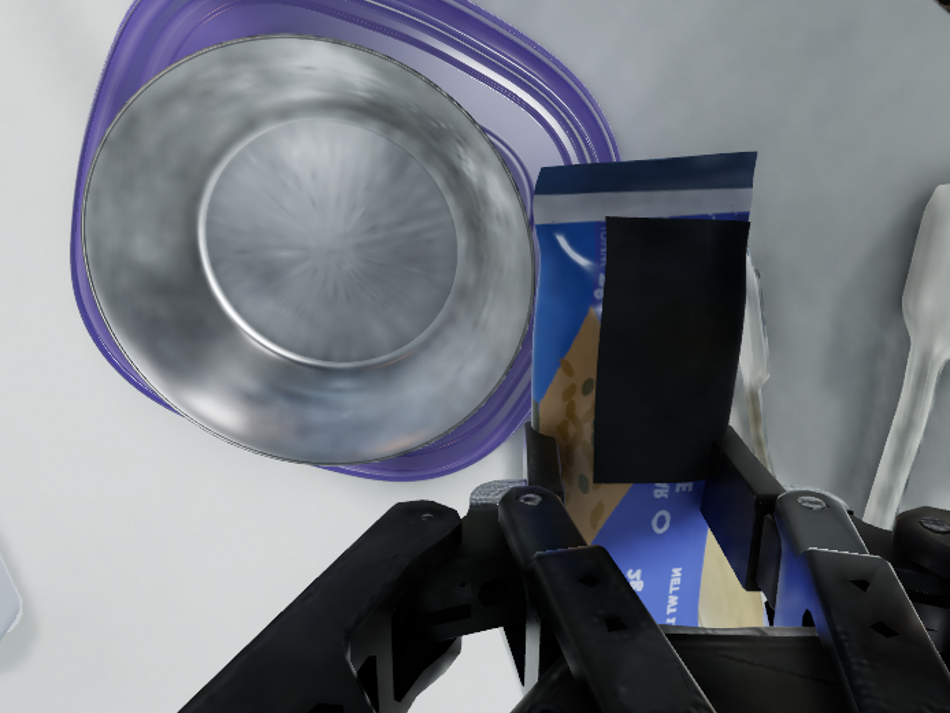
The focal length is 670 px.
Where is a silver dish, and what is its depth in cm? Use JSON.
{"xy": [327, 289], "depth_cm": 22.7}
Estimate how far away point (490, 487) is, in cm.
13.5
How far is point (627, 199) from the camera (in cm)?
13.8
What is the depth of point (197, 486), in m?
0.27
